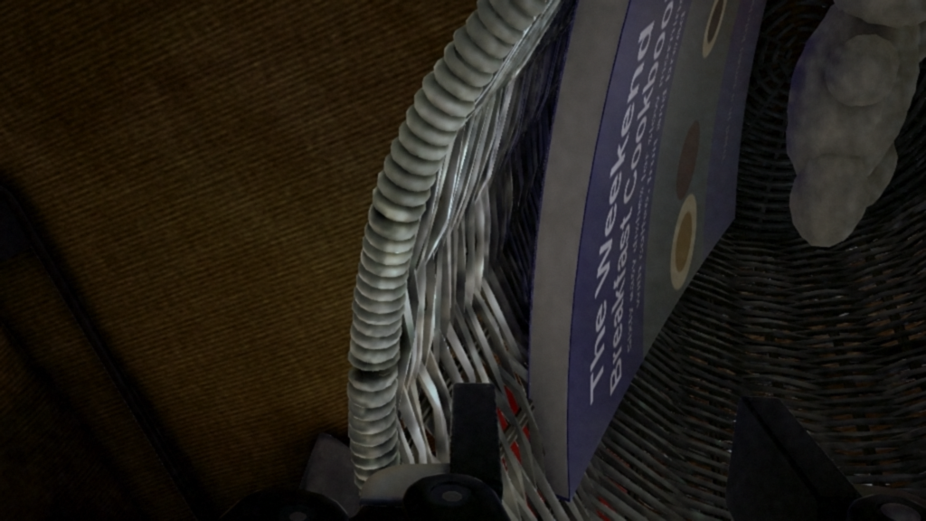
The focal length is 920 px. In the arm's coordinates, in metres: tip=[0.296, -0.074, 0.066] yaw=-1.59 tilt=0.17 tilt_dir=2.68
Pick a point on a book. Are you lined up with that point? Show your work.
Book: pixel (689, 90)
Spot straight below the gripper: (588, 256)
Offset right in the image ≈ 0.036 m
Offset up in the image ≈ 0.025 m
Image right, in the arm's axes = (cos(yaw), sin(yaw)) = (cos(-1.59), sin(-1.59)) = (-0.019, -1.000)
Image up, in the arm's axes = (-sin(yaw), cos(yaw)) = (1.000, -0.019)
Move = offset right * image right + offset up * image up = 0.036 * (-0.019, -1.000) + 0.025 * (1.000, -0.019) = (0.024, -0.036) m
Goal = tip + move = (0.296, -0.074) + (0.024, -0.036) = (0.320, -0.110) m
Length of the move = sqrt(0.024^2 + (-0.036)^2) = 0.043 m
Lined up (within 0.02 m)? 0.043 >= 0.02, so no
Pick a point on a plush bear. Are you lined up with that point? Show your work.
Plush bear: pixel (851, 150)
Spot straight below the gripper: (588, 256)
Offset right in the image ≈ 0.105 m
Offset up in the image ≈ 0.000 m
Image right, in the arm's axes = (cos(yaw), sin(yaw)) = (cos(-1.59), sin(-1.59)) = (-0.019, -1.000)
Image up, in the arm's axes = (-sin(yaw), cos(yaw)) = (1.000, -0.019)
Move = offset right * image right + offset up * image up = 0.105 * (-0.019, -1.000) + 0.000 * (1.000, -0.019) = (-0.002, -0.105) m
Goal = tip + move = (0.296, -0.074) + (-0.002, -0.105) = (0.294, -0.179) m
Length of the move = sqrt((-0.002)^2 + (-0.105)^2) = 0.105 m
Lined up (within 0.02 m)? 0.105 >= 0.02, so no
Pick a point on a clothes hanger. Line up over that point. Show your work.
Clothes hanger: pixel (16, 231)
Spot straight below the gripper: (588, 256)
Offset right in the image ≈ -0.279 m
Offset up in the image ≈ -0.100 m (as if seen from straight overhead; perspective puts the point's pixel above the landing spot)
Image right, in the arm's axes = (cos(yaw), sin(yaw)) = (cos(-1.59), sin(-1.59)) = (-0.019, -1.000)
Image up, in the arm's axes = (-sin(yaw), cos(yaw)) = (1.000, -0.019)
Move = offset right * image right + offset up * image up = -0.279 * (-0.019, -1.000) + (-0.100) * (1.000, -0.019) = (-0.095, 0.281) m
Goal = tip + move = (0.296, -0.074) + (-0.095, 0.281) = (0.201, 0.207) m
Length of the move = sqrt((-0.095)^2 + 0.281^2) = 0.297 m
Lined up before moving (within 0.02 m)? 0.297 >= 0.02, so no
